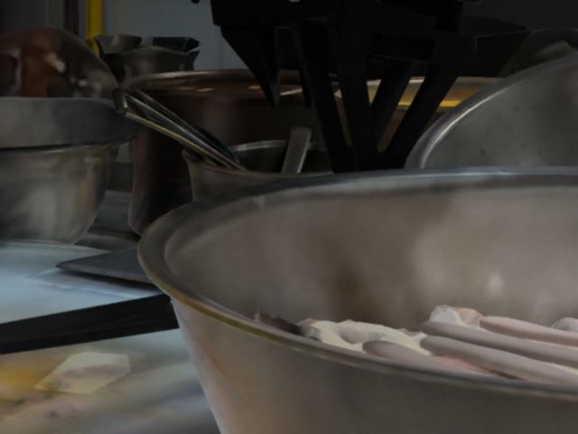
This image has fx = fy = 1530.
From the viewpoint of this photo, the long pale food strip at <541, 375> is 57 cm away.
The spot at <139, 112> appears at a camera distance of 113 cm.
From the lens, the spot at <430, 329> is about 62 cm away.
